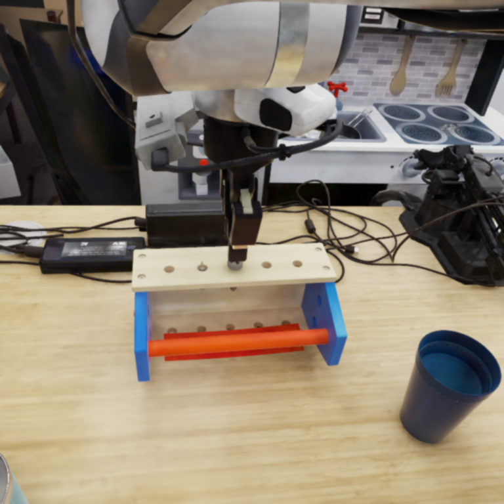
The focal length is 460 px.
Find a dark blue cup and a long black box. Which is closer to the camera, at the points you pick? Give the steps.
Dark blue cup: at (436, 420), depth ≈ 50.4 cm
Long black box: at (161, 229), depth ≈ 75.7 cm
Comparison: 50.4 < 75.7
Closer: dark blue cup
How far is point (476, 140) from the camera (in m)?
1.090
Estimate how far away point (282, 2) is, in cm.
27.4
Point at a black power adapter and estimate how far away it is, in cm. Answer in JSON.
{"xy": [110, 252], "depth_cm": 72.5}
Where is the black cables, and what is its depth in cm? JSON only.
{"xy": [23, 249], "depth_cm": 72.9}
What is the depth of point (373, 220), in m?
0.892
